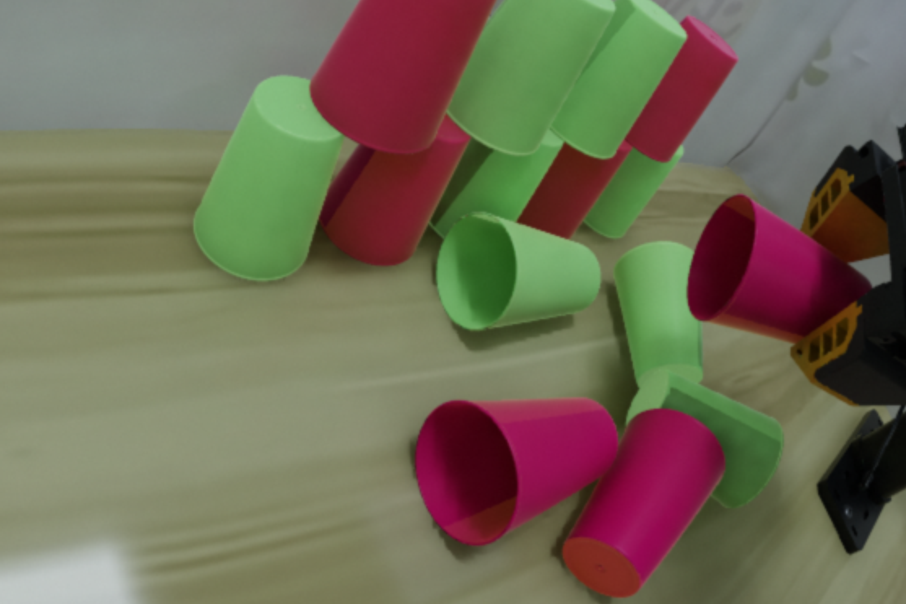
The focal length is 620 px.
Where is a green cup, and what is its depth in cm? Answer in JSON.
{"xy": [496, 277], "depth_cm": 35.5}
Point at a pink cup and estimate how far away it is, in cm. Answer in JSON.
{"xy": [762, 249], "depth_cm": 21.8}
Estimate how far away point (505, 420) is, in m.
0.227
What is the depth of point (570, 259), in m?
0.320
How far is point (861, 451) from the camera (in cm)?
39.9
